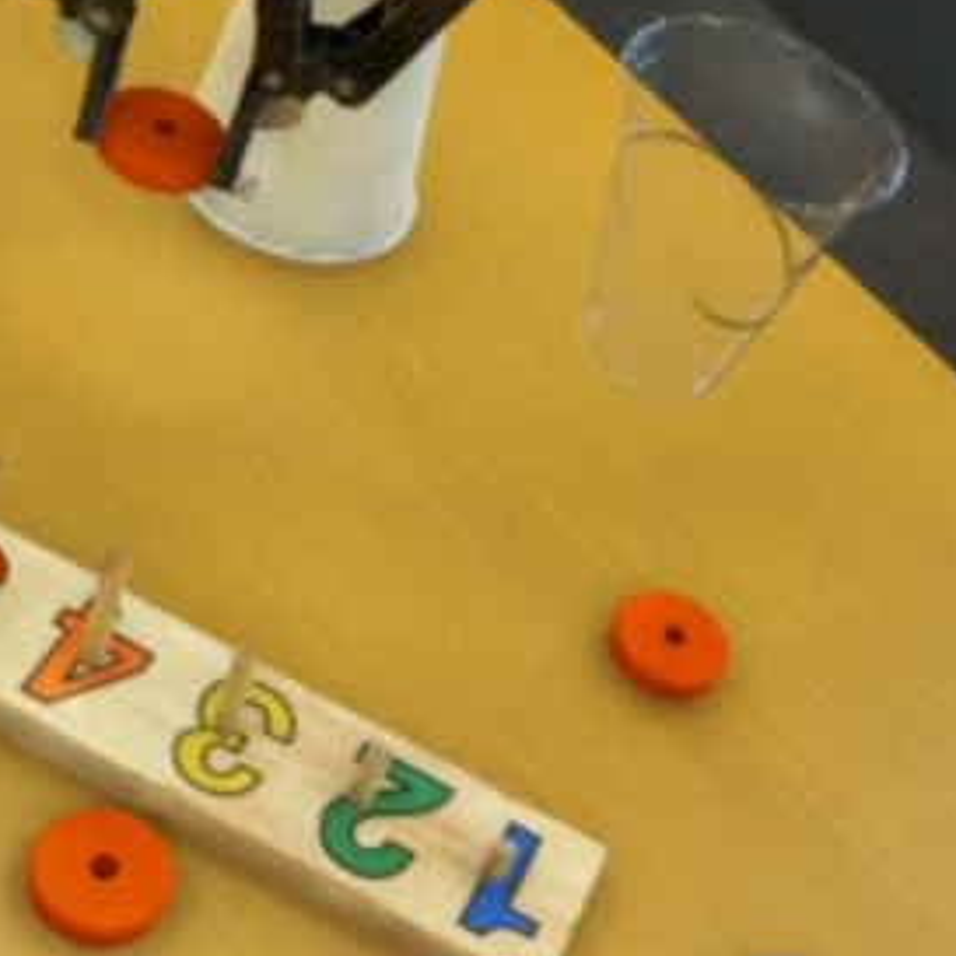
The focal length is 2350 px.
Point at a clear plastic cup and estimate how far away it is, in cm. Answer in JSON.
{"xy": [667, 295], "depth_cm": 75.2}
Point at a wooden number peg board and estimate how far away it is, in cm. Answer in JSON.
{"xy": [306, 824], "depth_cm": 61.8}
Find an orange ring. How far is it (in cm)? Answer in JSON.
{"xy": [138, 134], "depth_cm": 65.7}
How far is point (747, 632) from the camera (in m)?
0.735
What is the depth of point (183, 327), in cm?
75.4
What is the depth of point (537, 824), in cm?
64.1
